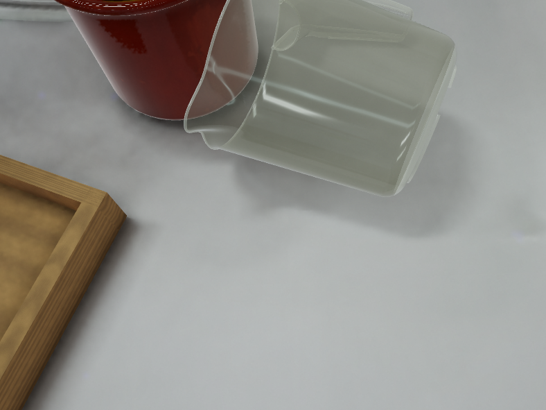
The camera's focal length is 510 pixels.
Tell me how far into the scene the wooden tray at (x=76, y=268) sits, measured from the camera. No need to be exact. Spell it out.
twenty-two centimetres
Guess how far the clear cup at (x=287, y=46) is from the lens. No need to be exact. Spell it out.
eighteen centimetres
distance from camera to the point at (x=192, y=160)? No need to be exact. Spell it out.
twenty-five centimetres
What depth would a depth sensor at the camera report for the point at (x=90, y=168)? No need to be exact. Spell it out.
twenty-six centimetres
